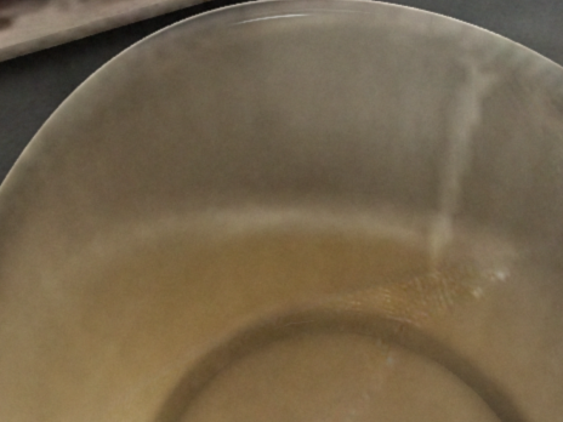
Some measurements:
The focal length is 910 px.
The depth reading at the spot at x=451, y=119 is 11 cm.
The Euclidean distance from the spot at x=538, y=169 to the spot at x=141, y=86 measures 5 cm.
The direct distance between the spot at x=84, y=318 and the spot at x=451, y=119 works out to 5 cm.
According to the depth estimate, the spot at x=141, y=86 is 10 cm from the camera.
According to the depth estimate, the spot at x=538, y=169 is 10 cm from the camera.
